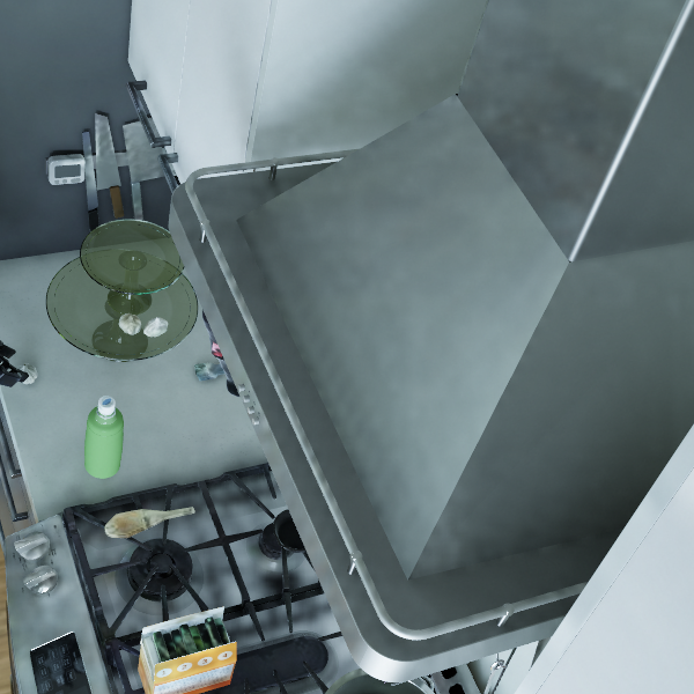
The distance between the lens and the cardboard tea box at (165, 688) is 1.95 metres.
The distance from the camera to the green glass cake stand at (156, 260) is 2.39 metres.
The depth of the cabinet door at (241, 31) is 1.73 metres.
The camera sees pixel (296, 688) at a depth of 2.12 metres.
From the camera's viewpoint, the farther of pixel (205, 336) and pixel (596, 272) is pixel (205, 336).
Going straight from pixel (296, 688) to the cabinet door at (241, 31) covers 1.12 metres.
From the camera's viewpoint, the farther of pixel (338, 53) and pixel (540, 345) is pixel (338, 53).
